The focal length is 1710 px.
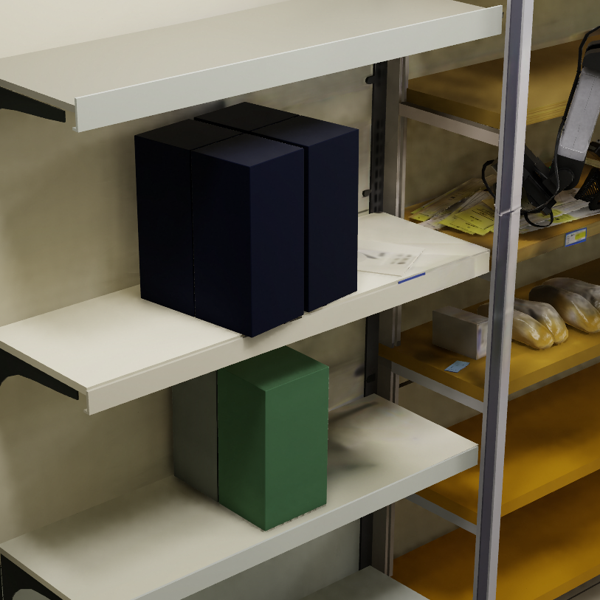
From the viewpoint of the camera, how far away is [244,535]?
3041 millimetres

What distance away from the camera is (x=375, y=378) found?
11.633 feet

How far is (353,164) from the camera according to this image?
9.508ft

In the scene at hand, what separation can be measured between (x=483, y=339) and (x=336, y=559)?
58.6cm

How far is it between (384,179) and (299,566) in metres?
0.831

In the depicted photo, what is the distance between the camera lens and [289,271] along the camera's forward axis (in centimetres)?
283.9

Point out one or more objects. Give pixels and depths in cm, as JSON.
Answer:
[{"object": "flat white sheet", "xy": [386, 258], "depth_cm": 313.9}, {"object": "green carton", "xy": [260, 437], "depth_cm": 298.2}, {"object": "navy carton", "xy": [252, 216], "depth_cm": 273.0}]

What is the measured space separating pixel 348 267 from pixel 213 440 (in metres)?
0.417

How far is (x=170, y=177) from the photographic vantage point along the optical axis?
282.7 cm

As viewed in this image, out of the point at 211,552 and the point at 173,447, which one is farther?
the point at 173,447

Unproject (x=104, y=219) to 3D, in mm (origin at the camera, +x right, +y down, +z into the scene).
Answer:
(-338, -139, 2946)

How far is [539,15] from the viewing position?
11.841ft

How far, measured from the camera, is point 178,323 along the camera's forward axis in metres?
2.868

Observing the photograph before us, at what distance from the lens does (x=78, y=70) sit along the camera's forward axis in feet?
8.664

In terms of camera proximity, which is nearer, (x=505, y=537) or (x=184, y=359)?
(x=184, y=359)

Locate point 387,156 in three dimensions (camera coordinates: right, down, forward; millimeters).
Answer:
(173, -283, 3367)

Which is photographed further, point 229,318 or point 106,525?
point 106,525

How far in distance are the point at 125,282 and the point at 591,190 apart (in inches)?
42.84
